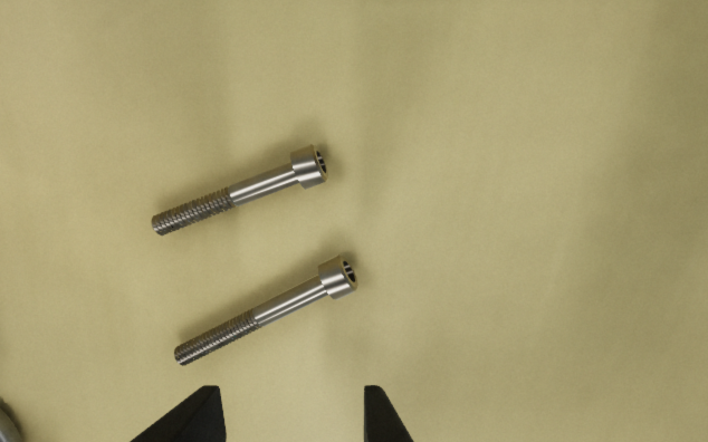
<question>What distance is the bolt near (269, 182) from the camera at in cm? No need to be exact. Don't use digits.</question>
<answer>Nine centimetres.</answer>
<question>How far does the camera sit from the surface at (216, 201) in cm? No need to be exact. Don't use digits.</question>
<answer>Ten centimetres.</answer>
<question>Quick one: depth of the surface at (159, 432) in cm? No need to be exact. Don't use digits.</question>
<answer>Six centimetres.</answer>
